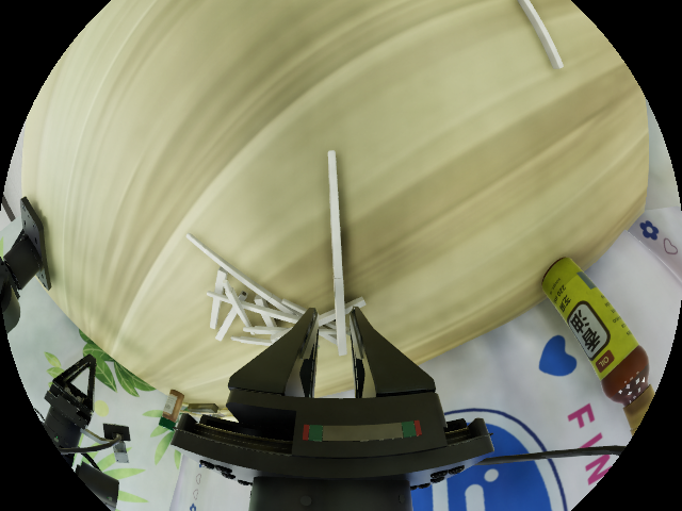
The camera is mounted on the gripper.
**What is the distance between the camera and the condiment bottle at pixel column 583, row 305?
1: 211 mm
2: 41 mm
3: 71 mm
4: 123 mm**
4

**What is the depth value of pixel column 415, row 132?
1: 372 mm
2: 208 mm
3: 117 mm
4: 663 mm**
3

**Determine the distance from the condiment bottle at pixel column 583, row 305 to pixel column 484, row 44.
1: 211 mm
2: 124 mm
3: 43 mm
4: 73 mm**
1

